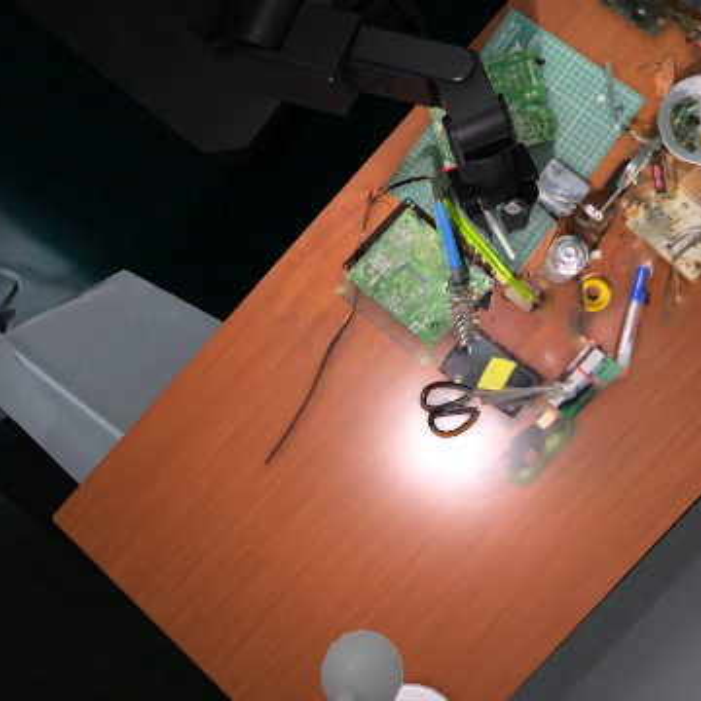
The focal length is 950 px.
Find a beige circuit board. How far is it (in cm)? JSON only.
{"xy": [663, 221], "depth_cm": 124.9}
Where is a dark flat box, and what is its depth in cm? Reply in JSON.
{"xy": [466, 357], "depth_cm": 126.7}
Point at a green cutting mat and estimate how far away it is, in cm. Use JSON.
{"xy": [590, 119], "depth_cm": 126.3}
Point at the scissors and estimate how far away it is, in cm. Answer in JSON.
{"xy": [450, 405], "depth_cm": 126.8}
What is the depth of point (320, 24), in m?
1.13
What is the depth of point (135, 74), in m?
1.85
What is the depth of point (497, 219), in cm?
127.5
